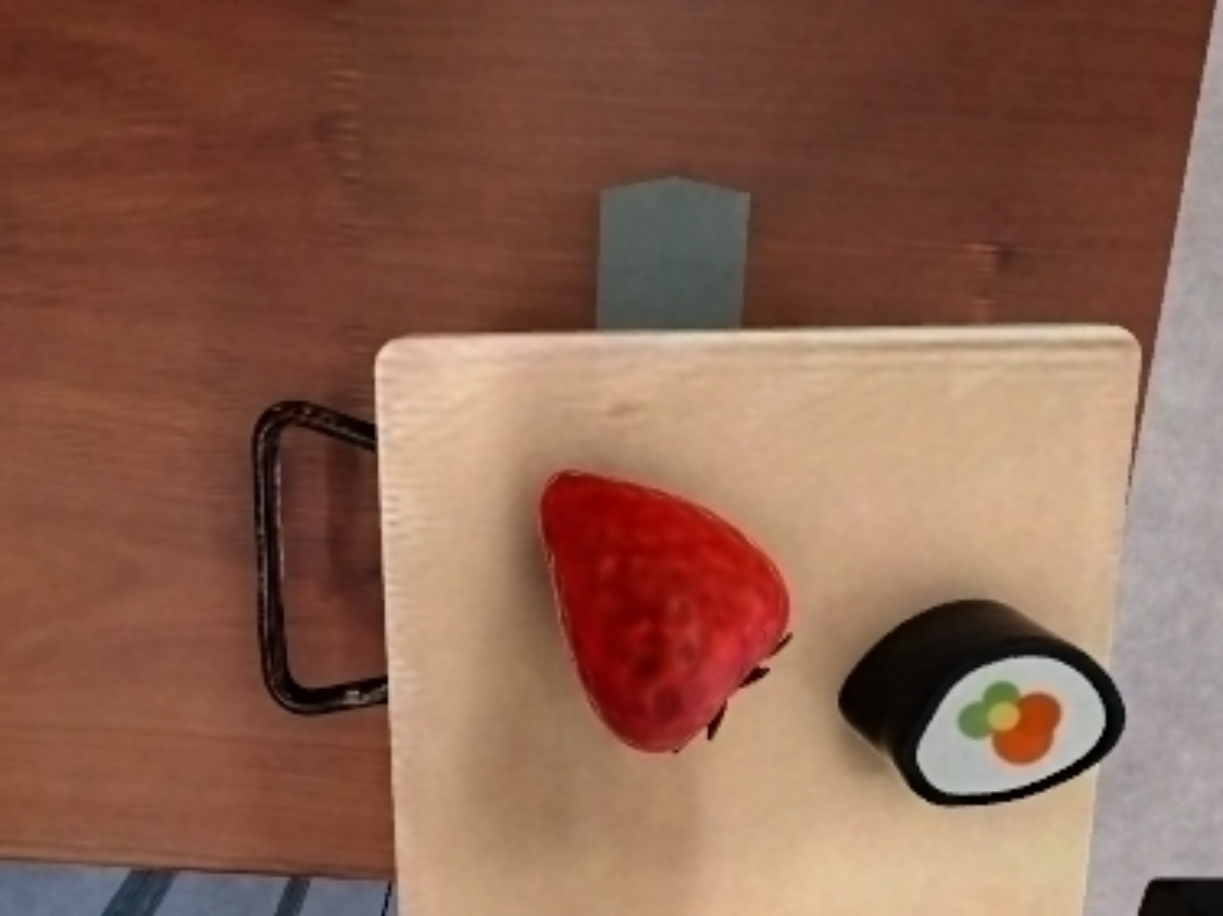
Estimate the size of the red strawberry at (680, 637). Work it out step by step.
True size ≈ 3.9 cm
Opposite edges: (647, 486), (701, 729)
Size in the image = √((701 − 647)² + (729 − 486)²) = 249 px
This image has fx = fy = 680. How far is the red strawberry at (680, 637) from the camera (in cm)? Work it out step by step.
Depth = focal length × true size ÷ size in the image = 680 × 3.9 ÷ 249 = 10.7 cm
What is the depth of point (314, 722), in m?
0.263
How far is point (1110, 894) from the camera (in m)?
1.023
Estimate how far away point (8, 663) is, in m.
0.262
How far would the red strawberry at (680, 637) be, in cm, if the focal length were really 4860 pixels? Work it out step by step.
Depth = focal length × true size ÷ size in the image = 4860 × 3.9 ÷ 249 = 76.1 cm
